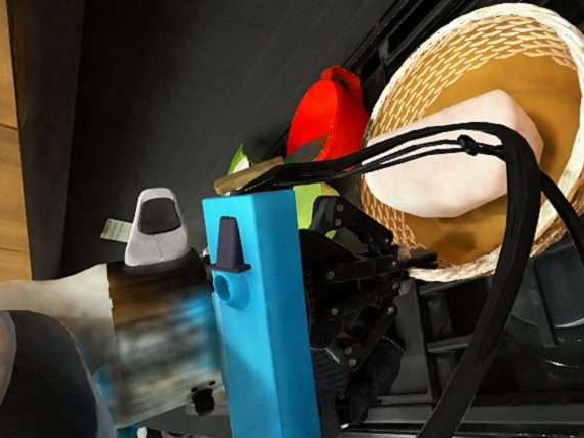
how far between the surface at [317, 371] and the surface at [74, 366]
0.336 m
In this image, which is closer: the surface at [431, 82] or the surface at [74, 366]?
The surface at [74, 366]
Checking: how far is the surface at [495, 94] from my camera right now?
0.277 m
Camera-wise, the surface at [10, 8] or the surface at [521, 378], which is closer?
The surface at [10, 8]
how far away is the surface at [237, 337] from the camera in this shot
0.165 m
What's the z-distance of the surface at [317, 371] from the camera?
0.439 m
